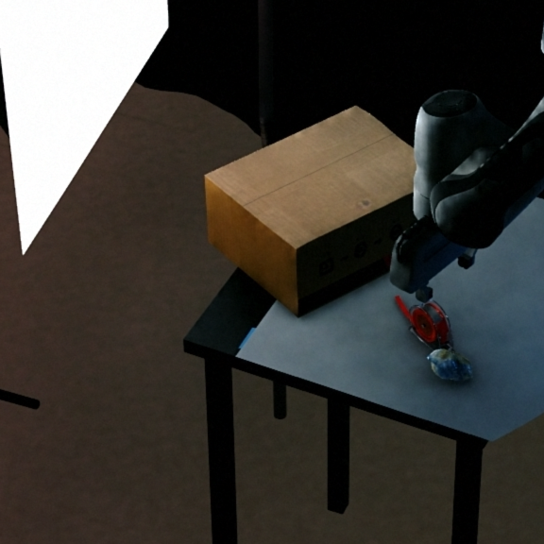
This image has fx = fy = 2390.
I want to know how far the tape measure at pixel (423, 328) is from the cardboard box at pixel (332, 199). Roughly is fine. 0.2 m
